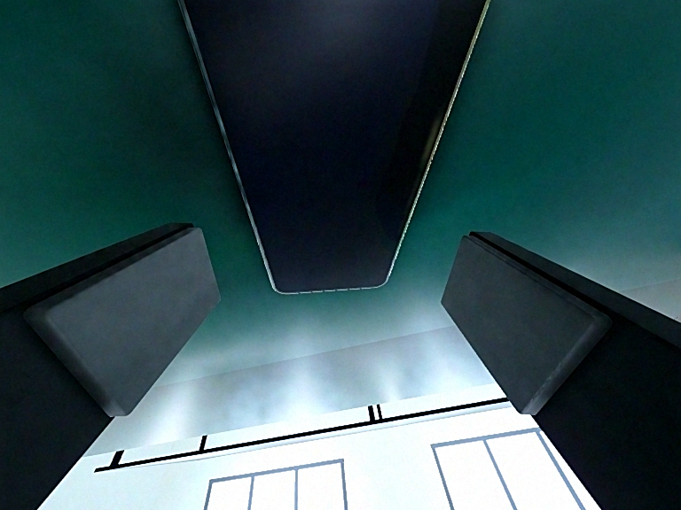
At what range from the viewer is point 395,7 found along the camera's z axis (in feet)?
0.169

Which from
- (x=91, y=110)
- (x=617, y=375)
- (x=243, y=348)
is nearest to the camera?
(x=617, y=375)

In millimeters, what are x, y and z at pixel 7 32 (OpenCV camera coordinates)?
(-87, -58, 53)

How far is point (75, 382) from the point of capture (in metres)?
0.034

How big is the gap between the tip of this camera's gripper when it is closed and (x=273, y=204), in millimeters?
42

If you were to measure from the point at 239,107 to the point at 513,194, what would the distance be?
0.135 metres

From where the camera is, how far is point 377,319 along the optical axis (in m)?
0.205

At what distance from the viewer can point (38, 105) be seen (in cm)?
6.4

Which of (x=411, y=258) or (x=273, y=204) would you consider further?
(x=411, y=258)

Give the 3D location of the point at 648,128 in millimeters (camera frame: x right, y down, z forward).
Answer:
(141, -58, 93)

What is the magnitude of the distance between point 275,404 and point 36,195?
0.535m

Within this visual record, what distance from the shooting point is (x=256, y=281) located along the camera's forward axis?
0.139 meters

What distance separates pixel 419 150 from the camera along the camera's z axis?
78 millimetres

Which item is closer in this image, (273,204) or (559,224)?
(273,204)

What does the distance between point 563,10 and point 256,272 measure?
0.543 feet

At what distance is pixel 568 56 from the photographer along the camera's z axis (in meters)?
0.070

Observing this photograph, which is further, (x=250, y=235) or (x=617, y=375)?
(x=250, y=235)

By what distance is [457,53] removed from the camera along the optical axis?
0.194 feet

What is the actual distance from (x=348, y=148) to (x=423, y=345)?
0.292 metres

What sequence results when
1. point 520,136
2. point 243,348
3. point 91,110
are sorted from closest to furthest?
point 91,110, point 520,136, point 243,348

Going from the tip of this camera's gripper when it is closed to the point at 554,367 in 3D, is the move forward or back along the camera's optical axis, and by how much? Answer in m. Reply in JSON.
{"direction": "back", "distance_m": 0.031}

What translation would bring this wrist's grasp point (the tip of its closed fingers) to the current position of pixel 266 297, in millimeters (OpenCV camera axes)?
(-54, 28, 87)

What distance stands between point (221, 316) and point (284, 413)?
0.583 meters

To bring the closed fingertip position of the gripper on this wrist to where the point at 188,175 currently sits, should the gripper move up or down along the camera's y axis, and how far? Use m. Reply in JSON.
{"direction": "up", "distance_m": 0.037}

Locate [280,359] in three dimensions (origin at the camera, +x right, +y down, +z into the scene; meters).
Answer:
(-0.075, 0.131, 0.255)

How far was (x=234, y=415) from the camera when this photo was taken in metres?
0.515
